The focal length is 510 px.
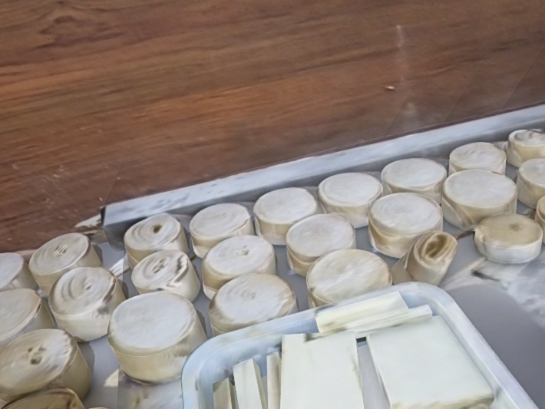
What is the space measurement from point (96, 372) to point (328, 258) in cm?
25.9

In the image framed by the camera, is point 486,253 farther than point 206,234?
No

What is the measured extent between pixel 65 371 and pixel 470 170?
1.707 ft

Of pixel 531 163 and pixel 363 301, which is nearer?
pixel 363 301

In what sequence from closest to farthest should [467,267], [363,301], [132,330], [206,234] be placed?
[363,301], [132,330], [467,267], [206,234]

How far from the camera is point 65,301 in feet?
1.833

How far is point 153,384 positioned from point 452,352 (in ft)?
0.909

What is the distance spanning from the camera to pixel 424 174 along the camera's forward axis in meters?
0.671

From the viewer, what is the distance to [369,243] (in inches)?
24.38

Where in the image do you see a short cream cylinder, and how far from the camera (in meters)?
[19, 369], 0.479 meters

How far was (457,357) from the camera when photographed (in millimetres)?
395

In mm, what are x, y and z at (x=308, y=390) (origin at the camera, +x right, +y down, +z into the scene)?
(28, 141, 384)

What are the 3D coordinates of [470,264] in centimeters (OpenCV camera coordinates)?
(22.3, 6.7, 55.8)

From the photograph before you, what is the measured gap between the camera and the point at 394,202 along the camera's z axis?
24.52 inches

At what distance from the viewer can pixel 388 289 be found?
18.20 inches

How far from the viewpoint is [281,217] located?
63.9cm

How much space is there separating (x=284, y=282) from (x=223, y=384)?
0.140 meters

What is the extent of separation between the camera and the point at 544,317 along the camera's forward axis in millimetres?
476
